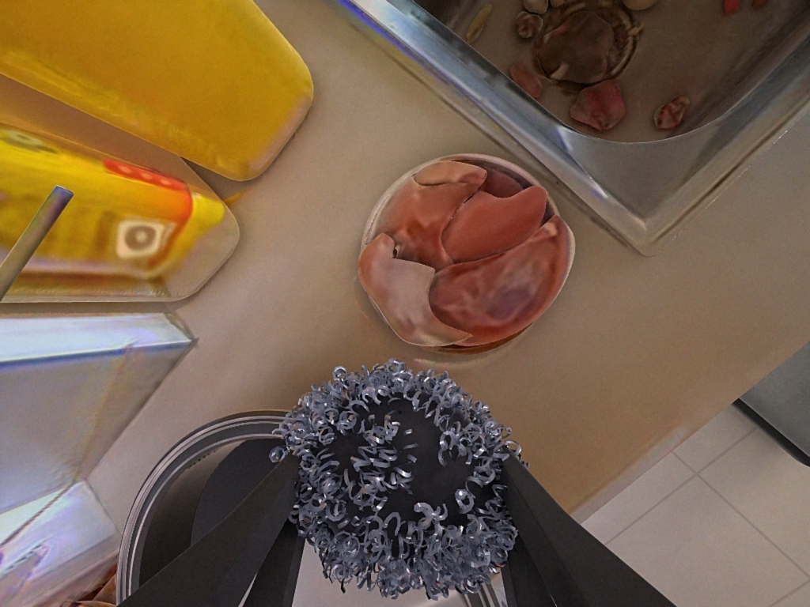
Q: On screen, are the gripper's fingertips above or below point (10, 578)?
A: above
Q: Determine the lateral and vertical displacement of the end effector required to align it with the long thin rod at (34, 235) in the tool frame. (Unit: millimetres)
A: 149 mm to the left, then 49 mm up
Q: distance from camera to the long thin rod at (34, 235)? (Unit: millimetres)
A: 144 mm
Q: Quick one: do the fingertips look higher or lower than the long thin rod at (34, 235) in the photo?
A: lower
